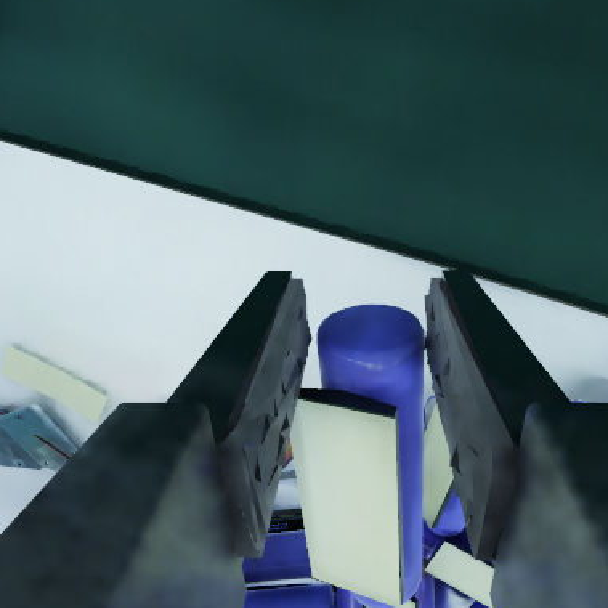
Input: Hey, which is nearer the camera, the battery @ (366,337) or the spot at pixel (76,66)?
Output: That would be the battery @ (366,337).
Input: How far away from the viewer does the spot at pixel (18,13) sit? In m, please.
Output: About 0.138 m from the camera.
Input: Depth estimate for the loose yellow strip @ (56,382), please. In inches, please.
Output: I'd estimate 7.8 in.
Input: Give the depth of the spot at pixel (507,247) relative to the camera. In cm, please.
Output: 12.9 cm from the camera.
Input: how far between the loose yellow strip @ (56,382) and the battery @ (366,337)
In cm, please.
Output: Roughly 17.5 cm.
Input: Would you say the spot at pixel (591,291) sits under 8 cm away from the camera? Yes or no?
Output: no
